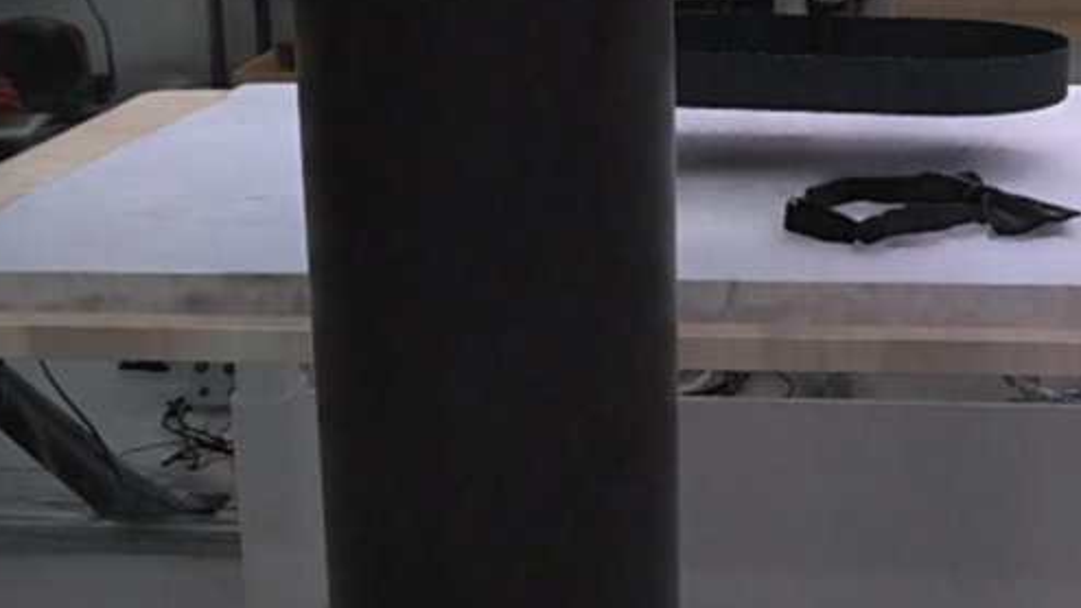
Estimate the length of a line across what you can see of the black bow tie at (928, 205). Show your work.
Actual size ≈ 13.0 cm
Edges: (785, 214), (1037, 199)
Size in the image = √((1037 - 785)² + (214 - 199)²) = 252 px
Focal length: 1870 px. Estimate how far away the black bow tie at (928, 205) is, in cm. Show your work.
Depth = focal length × actual size / size in the image = 1870 × 13.0 / 252 = 96.5 cm
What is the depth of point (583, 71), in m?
0.596
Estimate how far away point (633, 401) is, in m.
0.636
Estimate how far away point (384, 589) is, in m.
0.638
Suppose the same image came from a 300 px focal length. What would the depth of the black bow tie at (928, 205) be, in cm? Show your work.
Depth = focal length × actual size / size in the image = 300 × 13.0 / 252 = 15.5 cm
